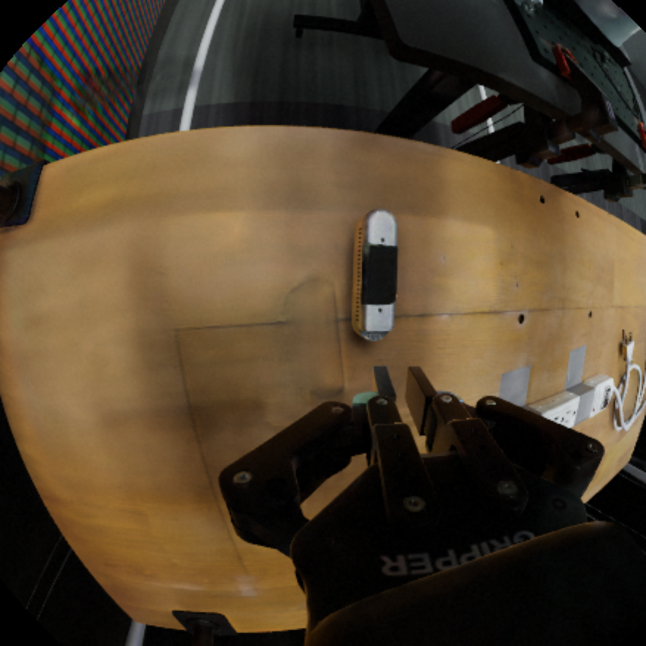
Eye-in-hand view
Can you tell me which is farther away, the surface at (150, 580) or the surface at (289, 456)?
surface at (150, 580)
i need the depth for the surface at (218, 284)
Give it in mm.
184
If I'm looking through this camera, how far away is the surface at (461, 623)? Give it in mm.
18
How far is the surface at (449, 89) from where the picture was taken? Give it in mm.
406
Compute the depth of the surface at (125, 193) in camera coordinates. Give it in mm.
160
